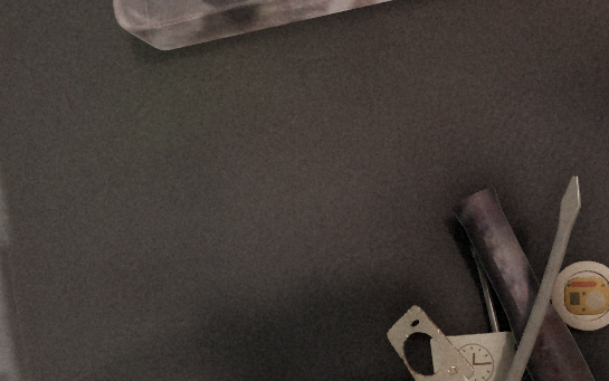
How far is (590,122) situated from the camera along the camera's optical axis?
0.438 ft

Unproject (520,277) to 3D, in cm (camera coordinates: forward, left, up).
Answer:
(12.1, -6.3, -2.5)

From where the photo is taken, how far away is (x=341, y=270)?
16.2cm

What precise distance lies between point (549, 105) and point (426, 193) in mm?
50

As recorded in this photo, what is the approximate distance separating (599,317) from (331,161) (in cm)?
10.4

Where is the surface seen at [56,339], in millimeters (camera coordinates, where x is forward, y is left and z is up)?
(208, 87, -60)

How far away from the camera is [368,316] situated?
15.5cm

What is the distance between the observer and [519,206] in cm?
13.9

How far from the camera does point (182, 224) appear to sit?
192 mm

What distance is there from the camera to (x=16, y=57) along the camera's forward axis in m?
0.234

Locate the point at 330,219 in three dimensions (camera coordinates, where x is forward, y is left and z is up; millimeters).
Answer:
(167, -12, -11)

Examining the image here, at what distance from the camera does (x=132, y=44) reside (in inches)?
8.37

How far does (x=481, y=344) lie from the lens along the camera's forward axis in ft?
0.432

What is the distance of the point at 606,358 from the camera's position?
0.118 metres

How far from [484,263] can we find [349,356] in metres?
0.059

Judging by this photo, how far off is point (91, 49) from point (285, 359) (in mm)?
139
